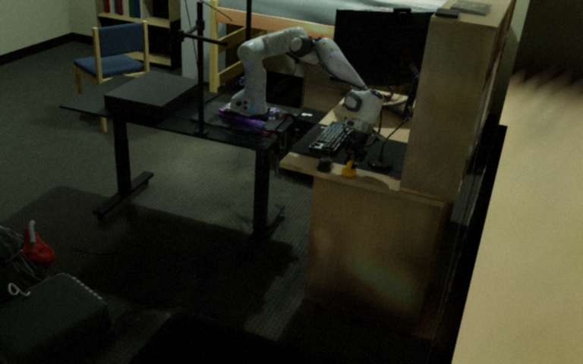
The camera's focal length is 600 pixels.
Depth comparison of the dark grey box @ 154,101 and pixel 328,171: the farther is the dark grey box @ 154,101.
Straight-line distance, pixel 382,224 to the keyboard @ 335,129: 0.61 m.
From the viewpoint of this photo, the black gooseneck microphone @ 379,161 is 2.83 m away.
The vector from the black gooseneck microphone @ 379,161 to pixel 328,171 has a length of 0.26 m.
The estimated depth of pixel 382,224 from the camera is 2.78 m.
